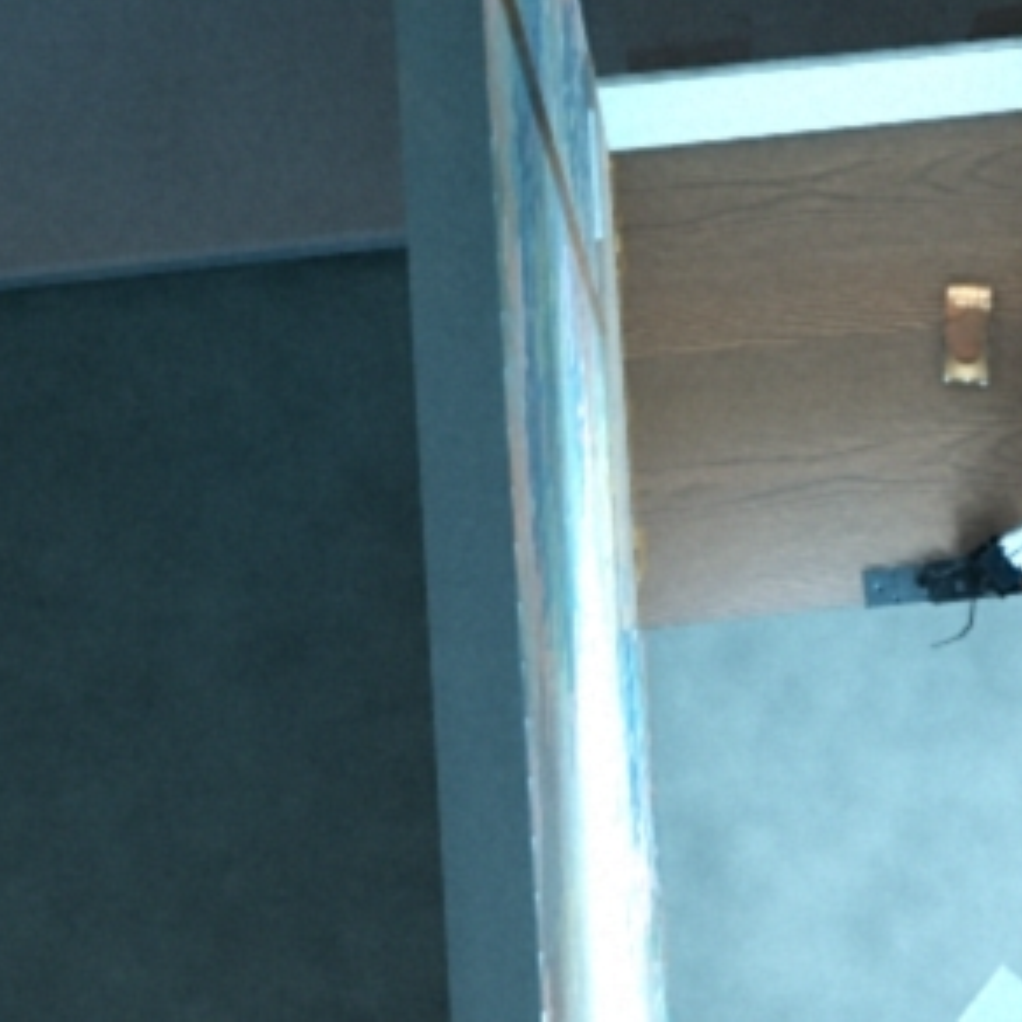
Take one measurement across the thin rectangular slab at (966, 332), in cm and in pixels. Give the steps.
Actual size ≈ 16.2 cm
Edges: (965, 380), (969, 283)
Size in the image = √((969 − 965)² + (380 − 283)²) = 97 px
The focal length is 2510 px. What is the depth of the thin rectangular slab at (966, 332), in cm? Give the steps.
Distance from the camera = focal length × actual size ÷ size in the image = 2510 × 16.2 ÷ 97 = 419.2 cm
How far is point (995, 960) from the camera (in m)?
4.79
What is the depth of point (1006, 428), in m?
4.14
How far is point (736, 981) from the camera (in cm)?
477.7
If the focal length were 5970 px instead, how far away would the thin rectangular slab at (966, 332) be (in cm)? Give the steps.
Distance from the camera = focal length × actual size ÷ size in the image = 5970 × 16.2 ÷ 97 = 997.1 cm
